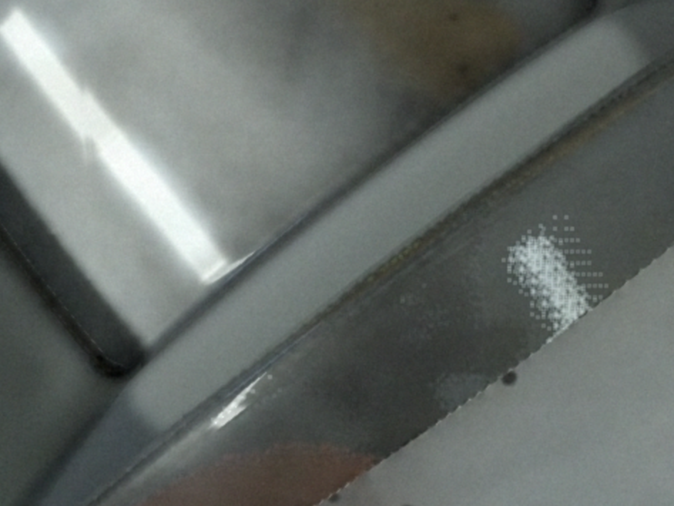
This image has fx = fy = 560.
The point at (361, 37) farther than the point at (346, 458) by in inches?
=> 2.4 inches
The point at (7, 12) farther than the point at (3, 425) by in inches?
=> 1.0 inches
The point at (174, 213) farther than the point at (307, 268) by in inches?
=> 1.8 inches
So how far is the point at (7, 12) from the point at (251, 111) in inches?
=> 2.8 inches
Estimate the distance that separates the point at (3, 425) and the point at (307, 268). In inches, please.
=> 2.7 inches
Distance of the point at (251, 111) from camera < 3 inches?
=> Nope
